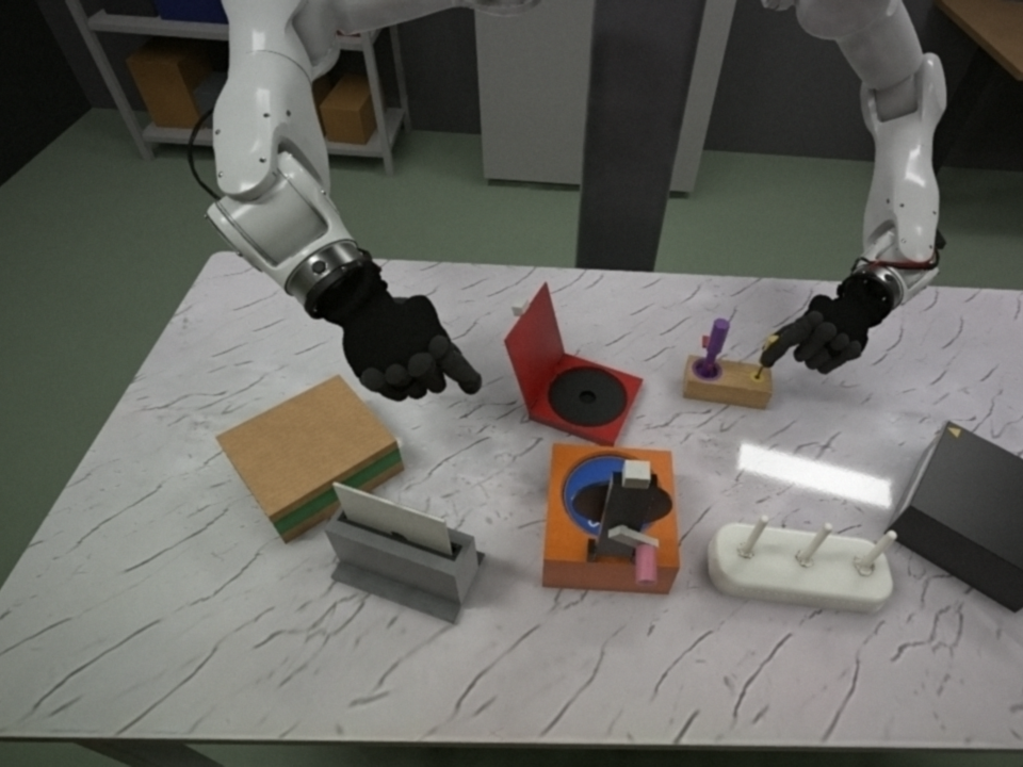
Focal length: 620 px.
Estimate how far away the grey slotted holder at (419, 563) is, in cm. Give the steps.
True size ≈ 17.9 cm
Endpoints: (324, 529), (472, 583)
Size in the image = √((472 - 324)² + (583 - 529)²) = 158 px
Depth = focal length × true size / size in the image = 620 × 17.9 / 158 = 70.2 cm
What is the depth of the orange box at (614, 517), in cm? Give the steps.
True size ≈ 17.8 cm
Endpoints: (609, 591), (619, 447)
Size in the image = √((619 - 609)² + (591 - 447)²) = 144 px
Depth = focal length × true size / size in the image = 620 × 17.8 / 144 = 76.6 cm
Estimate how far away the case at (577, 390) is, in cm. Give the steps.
True size ≈ 22.0 cm
Endpoints: (513, 326), (620, 433)
Size in the image = √((620 - 513)² + (433 - 326)²) = 151 px
Depth = focal length × true size / size in the image = 620 × 22.0 / 151 = 90.3 cm
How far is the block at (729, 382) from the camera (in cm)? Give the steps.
True size ≈ 13.4 cm
Endpoints: (684, 376), (772, 389)
Size in the image = √((772 - 684)² + (389 - 376)²) = 89 px
Depth = focal length × true size / size in the image = 620 × 13.4 / 89 = 93.3 cm
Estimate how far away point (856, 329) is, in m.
0.850
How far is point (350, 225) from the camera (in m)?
2.400
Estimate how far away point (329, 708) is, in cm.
65.2
